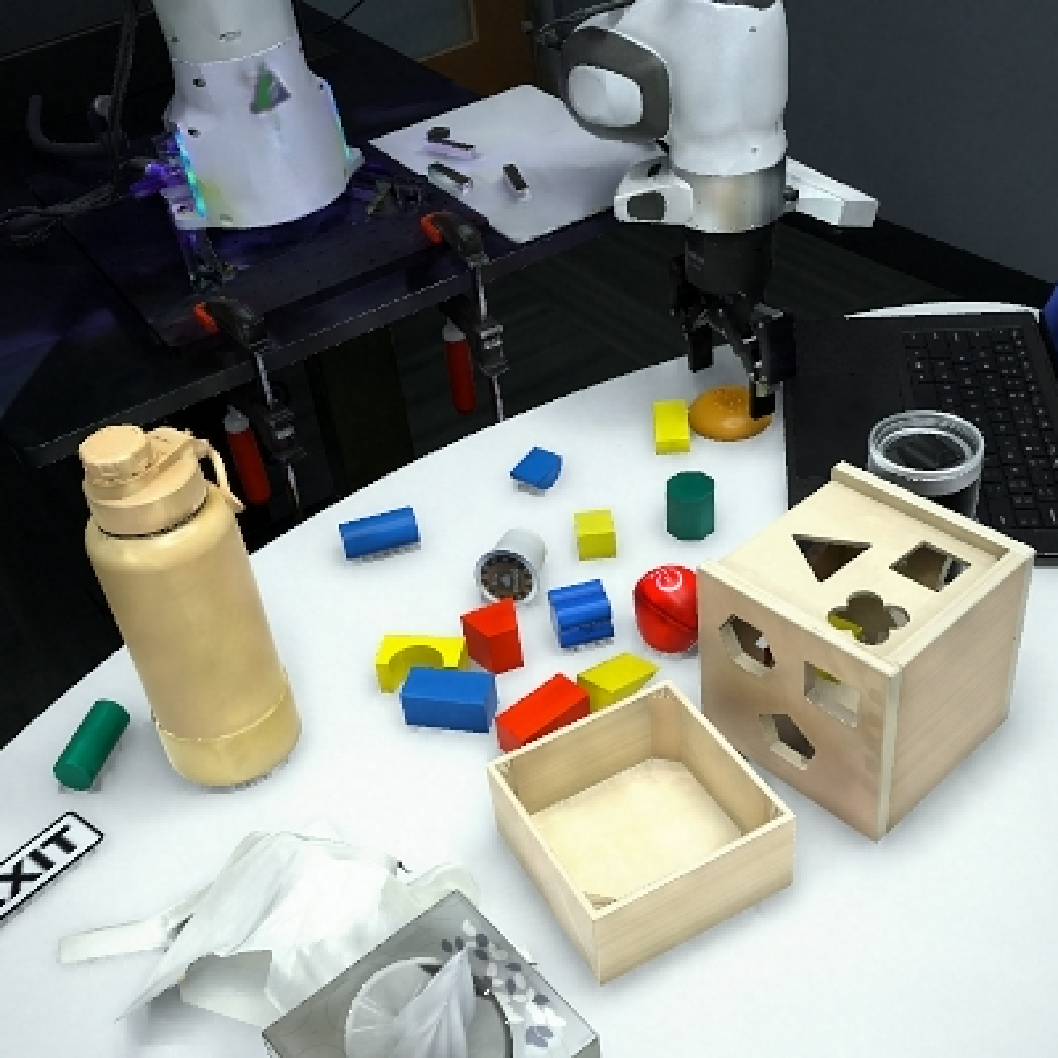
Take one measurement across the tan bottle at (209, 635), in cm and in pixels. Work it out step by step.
Actual size ~ 8.8 cm
Endpoints: (132, 661), (266, 616)
Size in pixels = sqrt((266 - 132)**2 + (661 - 616)**2) = 141 px
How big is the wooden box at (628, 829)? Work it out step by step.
Actual size ~ 14.5 cm
Endpoints: (531, 881), (748, 766)
Size in pixels = sqrt((748 - 531)**2 + (881 - 766)**2) = 246 px
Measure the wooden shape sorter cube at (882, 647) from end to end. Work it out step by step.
Actual size ~ 20.5 cm
Endpoints: (735, 549), (999, 725)
Size in pixels = sqrt((999 - 735)**2 + (725 - 549)**2) = 317 px
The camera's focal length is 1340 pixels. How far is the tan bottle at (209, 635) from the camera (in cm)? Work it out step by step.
Depth = focal length * actual size / size in pixels = 1340 * 8.8 / 141 = 83.6 cm
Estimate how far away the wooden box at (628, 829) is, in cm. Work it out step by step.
Depth = focal length * actual size / size in pixels = 1340 * 14.5 / 246 = 79.0 cm
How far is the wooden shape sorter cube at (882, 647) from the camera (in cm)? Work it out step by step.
Depth = focal length * actual size / size in pixels = 1340 * 20.5 / 317 = 86.7 cm
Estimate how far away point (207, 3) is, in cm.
105.9
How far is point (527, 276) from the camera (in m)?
2.895
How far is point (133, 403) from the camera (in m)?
1.044
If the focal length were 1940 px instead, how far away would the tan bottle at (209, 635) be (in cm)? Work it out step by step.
Depth = focal length * actual size / size in pixels = 1940 * 8.8 / 141 = 121.1 cm
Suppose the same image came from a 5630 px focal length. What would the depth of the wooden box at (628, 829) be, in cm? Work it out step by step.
Depth = focal length * actual size / size in pixels = 5630 * 14.5 / 246 = 331.8 cm
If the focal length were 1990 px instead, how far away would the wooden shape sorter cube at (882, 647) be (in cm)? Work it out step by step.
Depth = focal length * actual size / size in pixels = 1990 * 20.5 / 317 = 128.7 cm
